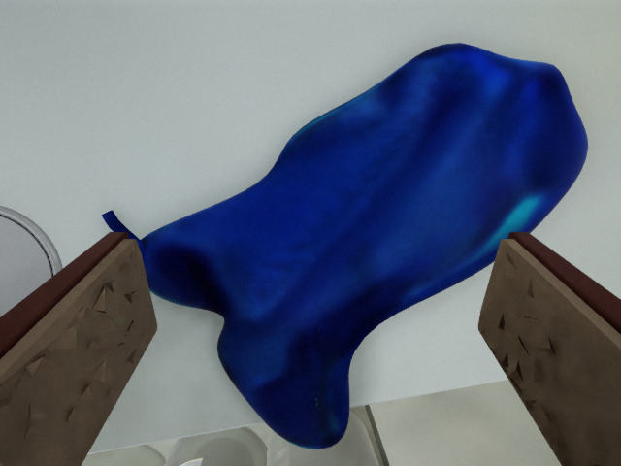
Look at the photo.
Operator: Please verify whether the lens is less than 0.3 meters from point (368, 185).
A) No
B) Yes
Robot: B
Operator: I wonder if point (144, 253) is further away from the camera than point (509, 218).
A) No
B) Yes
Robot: B
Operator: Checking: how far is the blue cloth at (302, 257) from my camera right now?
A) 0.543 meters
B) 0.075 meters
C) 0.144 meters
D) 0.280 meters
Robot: C
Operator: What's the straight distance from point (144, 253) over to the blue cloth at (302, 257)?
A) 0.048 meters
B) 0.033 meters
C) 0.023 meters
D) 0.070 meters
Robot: D
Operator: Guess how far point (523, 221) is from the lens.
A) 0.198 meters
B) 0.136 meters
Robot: B
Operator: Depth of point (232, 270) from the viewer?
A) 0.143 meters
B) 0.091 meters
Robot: A
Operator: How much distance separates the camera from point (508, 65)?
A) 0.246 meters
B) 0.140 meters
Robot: B
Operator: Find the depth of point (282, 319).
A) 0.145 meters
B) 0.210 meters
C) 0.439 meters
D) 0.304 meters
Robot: A
